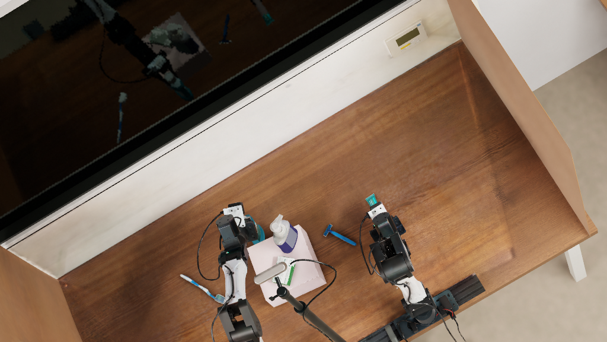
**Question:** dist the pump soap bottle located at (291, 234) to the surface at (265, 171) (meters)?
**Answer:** 0.35 m

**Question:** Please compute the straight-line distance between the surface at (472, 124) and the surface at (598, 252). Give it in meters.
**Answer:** 0.85 m

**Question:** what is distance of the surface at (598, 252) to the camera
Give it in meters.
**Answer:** 4.46 m

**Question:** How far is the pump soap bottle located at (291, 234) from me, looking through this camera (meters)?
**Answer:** 3.84 m

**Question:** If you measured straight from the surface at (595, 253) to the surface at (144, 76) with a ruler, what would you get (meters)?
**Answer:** 1.88 m

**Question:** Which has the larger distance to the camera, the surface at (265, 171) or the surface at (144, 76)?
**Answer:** The surface at (265, 171)

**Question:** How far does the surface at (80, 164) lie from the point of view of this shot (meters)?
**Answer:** 3.75 m

